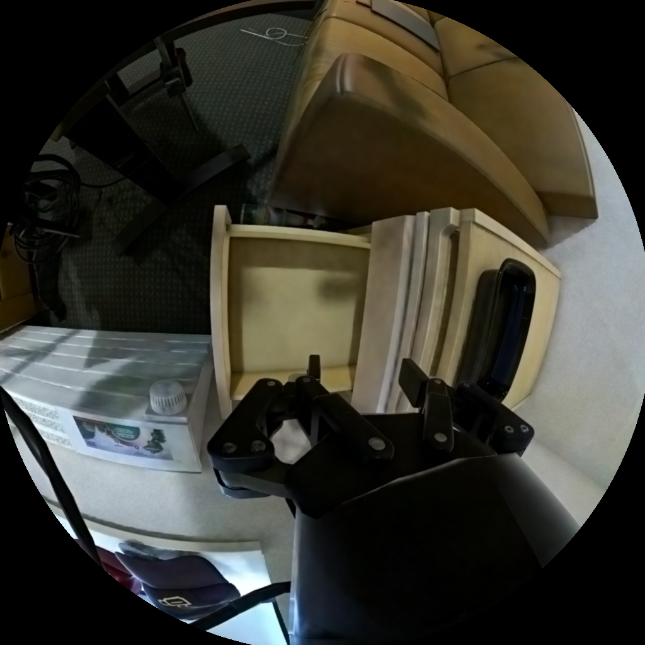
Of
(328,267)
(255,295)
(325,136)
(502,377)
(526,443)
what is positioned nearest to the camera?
(526,443)

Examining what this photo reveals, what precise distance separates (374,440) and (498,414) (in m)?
0.070

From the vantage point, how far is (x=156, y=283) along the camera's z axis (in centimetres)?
71.1

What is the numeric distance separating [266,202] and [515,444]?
926mm

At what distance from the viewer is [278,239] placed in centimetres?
45.9

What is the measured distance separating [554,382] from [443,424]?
2.381 feet

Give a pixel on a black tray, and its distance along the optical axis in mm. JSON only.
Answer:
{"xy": [496, 332], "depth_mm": 274}

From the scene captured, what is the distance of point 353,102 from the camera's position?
0.168 metres

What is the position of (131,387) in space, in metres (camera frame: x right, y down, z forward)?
(-0.378, 0.129, 0.325)

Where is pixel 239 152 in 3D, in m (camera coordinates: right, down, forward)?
(-0.299, -0.609, 0.619)

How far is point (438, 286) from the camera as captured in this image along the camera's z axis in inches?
10.18

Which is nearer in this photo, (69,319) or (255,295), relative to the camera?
(255,295)

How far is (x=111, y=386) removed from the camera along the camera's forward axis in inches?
12.00

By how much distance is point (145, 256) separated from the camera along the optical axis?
2.187ft

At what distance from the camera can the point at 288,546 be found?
216 millimetres

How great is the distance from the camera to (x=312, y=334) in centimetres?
54.4

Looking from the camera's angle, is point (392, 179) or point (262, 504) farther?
point (392, 179)

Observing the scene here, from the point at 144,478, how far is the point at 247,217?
2.590 ft
